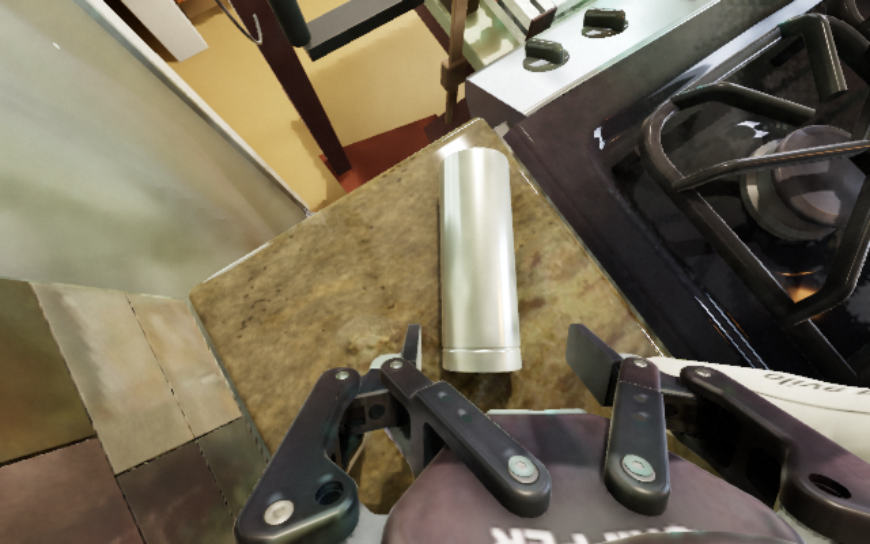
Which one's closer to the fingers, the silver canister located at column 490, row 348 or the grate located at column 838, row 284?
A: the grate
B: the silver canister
B
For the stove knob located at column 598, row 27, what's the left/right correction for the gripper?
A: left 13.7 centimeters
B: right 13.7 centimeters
B
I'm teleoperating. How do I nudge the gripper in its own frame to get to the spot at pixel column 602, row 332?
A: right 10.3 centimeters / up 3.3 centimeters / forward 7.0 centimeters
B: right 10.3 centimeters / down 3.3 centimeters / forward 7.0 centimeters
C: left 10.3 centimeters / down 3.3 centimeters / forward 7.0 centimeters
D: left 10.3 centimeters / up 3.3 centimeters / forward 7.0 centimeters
B
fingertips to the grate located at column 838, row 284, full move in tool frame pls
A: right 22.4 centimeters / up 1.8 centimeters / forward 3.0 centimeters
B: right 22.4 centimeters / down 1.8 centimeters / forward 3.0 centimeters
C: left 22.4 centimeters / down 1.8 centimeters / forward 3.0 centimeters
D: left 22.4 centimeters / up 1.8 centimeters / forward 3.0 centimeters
A
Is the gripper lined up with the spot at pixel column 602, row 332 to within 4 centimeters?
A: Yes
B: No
B
